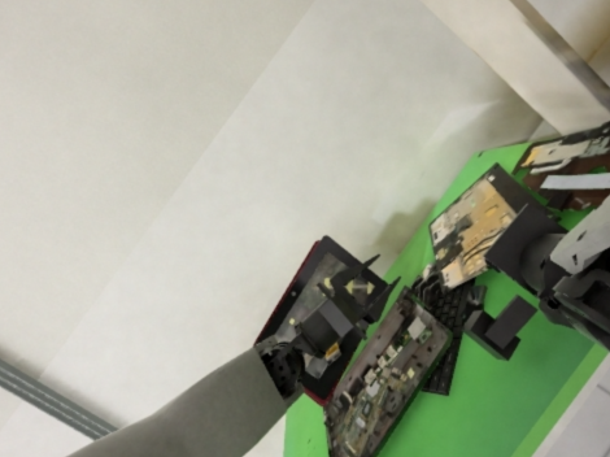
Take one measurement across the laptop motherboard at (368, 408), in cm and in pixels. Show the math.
Actual span ≈ 14.4 cm
Endpoints: (343, 448), (395, 368)
Span in pixels = √((395 - 343)² + (448 - 368)²) = 95 px
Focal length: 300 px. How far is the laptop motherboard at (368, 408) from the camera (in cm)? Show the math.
Depth = focal length × actual span / span in pixels = 300 × 14.4 / 95 = 45.5 cm
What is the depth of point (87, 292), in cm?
65.7
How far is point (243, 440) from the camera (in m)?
0.318
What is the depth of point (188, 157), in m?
0.658
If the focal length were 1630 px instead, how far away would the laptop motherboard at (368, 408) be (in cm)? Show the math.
Depth = focal length × actual span / span in pixels = 1630 × 14.4 / 95 = 247.1 cm
